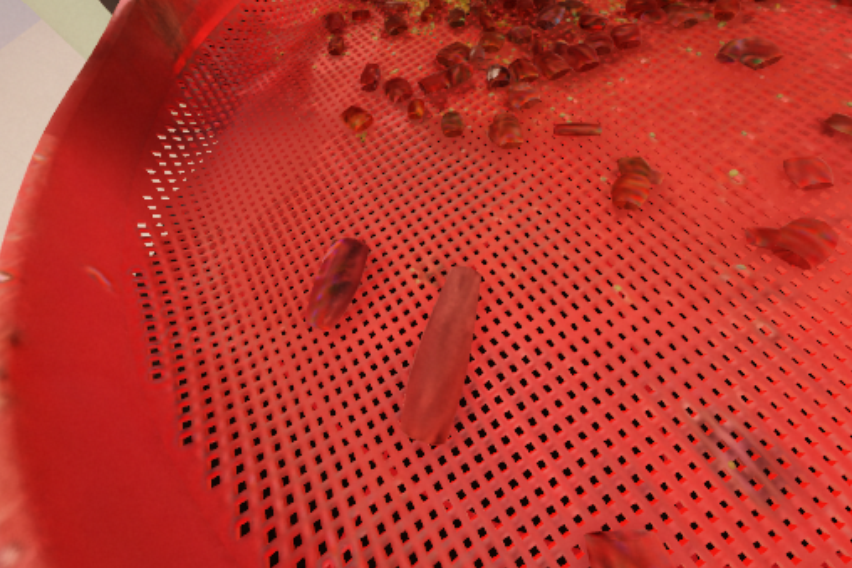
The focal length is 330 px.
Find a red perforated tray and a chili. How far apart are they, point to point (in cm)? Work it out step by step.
Red perforated tray: at (81, 464), depth ≈ 9.4 cm
Chili: at (448, 356), depth ≈ 12.3 cm
Difference in the image plane ≈ 11.4 cm
Depth difference = 12.3 - 9.4 = 2.9 cm
Straight-line distance = sqrt(difference in the image plane^2 + depth difference^2) = sqrt(11.4^2 + 2.9^2) = 11.8 cm
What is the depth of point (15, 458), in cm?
8.5
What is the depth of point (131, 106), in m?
0.191
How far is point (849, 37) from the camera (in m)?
0.170
